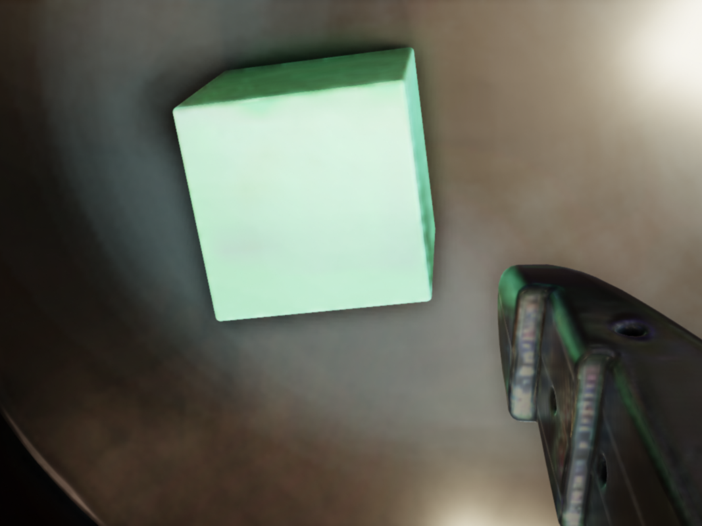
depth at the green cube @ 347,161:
82 mm
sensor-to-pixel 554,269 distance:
69 mm
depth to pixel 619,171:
100 mm
